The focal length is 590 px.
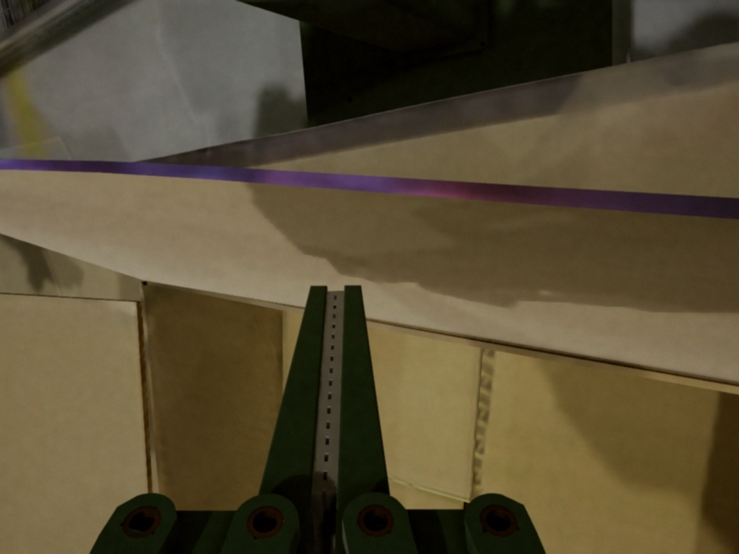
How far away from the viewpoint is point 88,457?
397 mm

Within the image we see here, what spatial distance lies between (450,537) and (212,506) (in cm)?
40.4

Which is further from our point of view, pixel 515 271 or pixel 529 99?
pixel 529 99

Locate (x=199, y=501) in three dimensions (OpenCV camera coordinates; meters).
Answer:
(-0.128, 0.169, 0.440)

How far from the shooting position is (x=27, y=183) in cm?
16.7

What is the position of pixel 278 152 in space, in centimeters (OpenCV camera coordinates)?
(-7.8, -10.6, 50.2)

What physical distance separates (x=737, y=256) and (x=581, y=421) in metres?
0.33

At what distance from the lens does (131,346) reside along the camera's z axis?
38.3 centimetres

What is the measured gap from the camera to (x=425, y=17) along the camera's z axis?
0.79 metres

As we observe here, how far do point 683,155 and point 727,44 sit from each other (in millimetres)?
65

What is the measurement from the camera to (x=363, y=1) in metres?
0.68

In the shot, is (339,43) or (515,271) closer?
(515,271)

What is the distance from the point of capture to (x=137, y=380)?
0.39 meters

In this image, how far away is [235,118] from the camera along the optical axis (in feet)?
5.33

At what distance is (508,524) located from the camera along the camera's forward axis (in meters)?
0.10

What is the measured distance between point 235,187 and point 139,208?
0.06m

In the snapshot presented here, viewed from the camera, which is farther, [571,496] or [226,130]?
[226,130]
